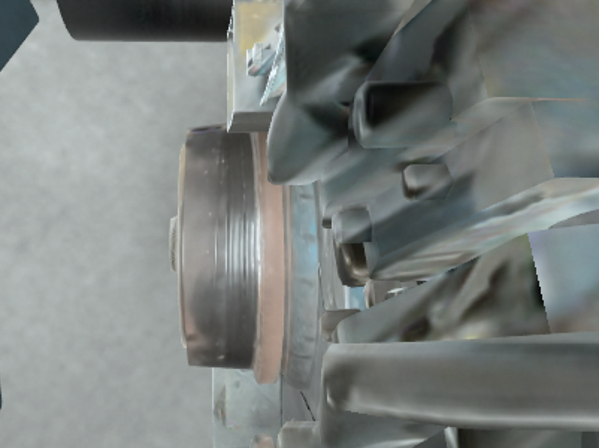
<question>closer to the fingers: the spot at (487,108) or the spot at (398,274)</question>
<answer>the spot at (487,108)</answer>
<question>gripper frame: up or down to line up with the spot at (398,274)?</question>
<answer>down</answer>
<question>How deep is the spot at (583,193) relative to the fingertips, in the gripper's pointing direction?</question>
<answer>7.0 centimeters</answer>
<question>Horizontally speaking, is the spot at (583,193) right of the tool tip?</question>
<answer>yep</answer>
